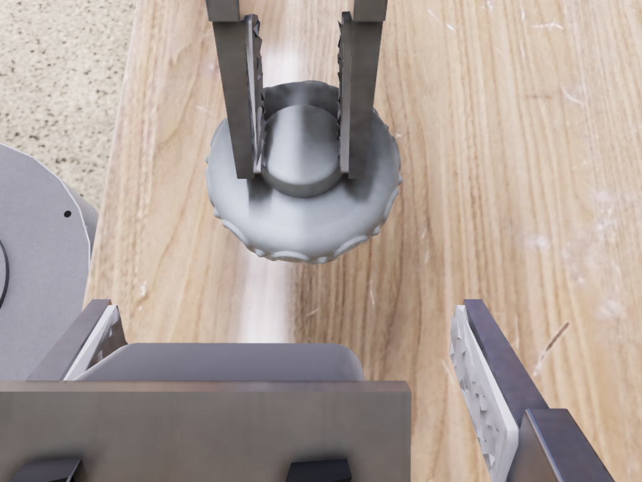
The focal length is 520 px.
| nearest pick (the spot at pixel column 310, row 185, the spot at pixel column 180, row 34) | the spot at pixel column 310, row 185 |
| camera-to-spot at pixel column 451, row 235 distance | 0.319 m |
| further back: the spot at pixel column 348, row 292 or the spot at pixel column 204, row 64 | the spot at pixel column 204, row 64 |
| far object the spot at pixel column 99, row 22 vs the spot at pixel column 36, row 221 | the spot at pixel column 99, row 22 |
| true distance the spot at pixel column 451, row 235 to the spot at pixel column 99, row 22 | 1.425 m |
| real distance the spot at pixel column 348, row 292 to the spot at pixel column 204, row 64 | 0.186 m |
